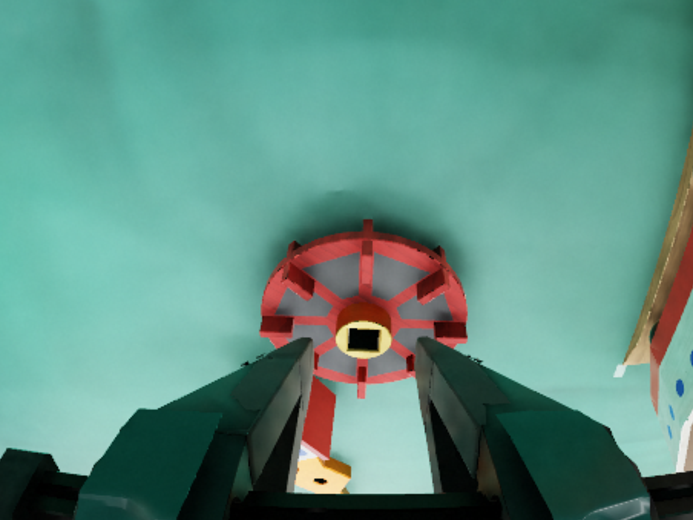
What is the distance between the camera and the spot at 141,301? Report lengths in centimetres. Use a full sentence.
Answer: The distance between the lens and the spot at 141,301 is 18.3 cm.
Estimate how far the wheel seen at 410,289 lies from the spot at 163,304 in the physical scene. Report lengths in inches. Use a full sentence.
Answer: The segment joining the spot at 163,304 and the wheel seen at 410,289 has a length of 3.6 in.
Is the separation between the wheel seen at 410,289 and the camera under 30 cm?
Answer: Yes
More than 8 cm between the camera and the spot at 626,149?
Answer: Yes
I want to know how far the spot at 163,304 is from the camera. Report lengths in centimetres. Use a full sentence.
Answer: The range from the camera to the spot at 163,304 is 18.3 cm.
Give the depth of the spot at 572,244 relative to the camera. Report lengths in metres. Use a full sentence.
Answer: The camera is separated from the spot at 572,244 by 0.157 m.
